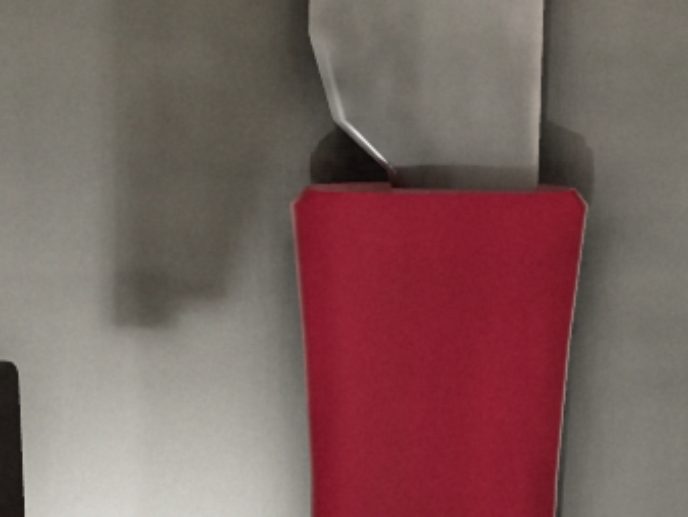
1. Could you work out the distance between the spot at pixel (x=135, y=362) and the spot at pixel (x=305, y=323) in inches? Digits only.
0.5
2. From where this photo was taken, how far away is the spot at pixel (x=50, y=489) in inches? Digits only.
4.1
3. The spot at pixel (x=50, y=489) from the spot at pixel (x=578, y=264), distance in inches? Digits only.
1.5
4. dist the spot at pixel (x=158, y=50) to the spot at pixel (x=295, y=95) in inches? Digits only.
0.4
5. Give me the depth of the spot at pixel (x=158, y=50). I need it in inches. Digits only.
3.9
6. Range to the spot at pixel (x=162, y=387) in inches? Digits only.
4.0
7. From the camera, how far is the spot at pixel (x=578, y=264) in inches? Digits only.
3.8
